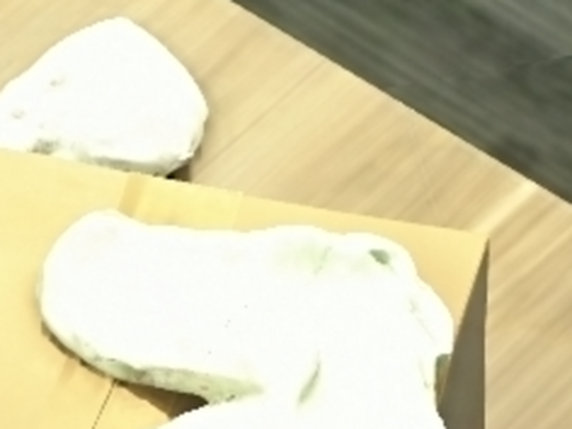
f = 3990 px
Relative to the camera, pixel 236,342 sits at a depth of 2.19 m.
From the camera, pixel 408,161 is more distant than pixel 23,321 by 0.43 m.
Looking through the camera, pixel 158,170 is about 2.66 m away.
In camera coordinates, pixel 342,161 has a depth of 2.70 m.
